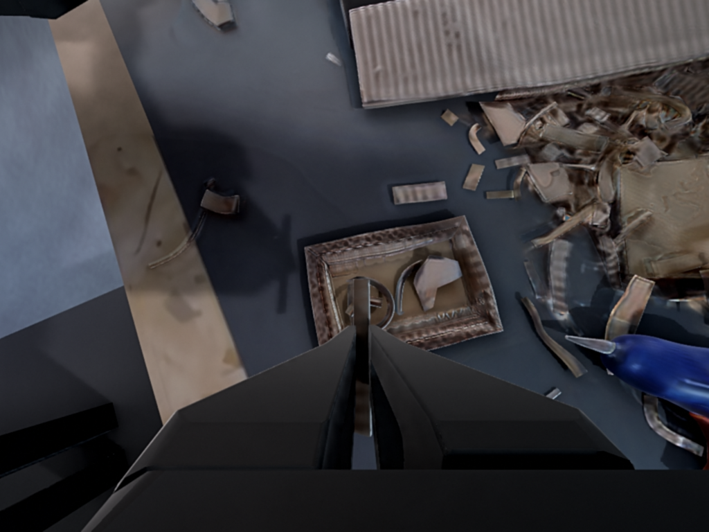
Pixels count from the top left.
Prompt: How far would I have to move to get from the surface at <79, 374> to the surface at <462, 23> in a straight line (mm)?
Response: 855

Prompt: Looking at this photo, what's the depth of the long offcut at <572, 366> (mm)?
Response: 145

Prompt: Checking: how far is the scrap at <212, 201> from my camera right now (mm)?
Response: 165

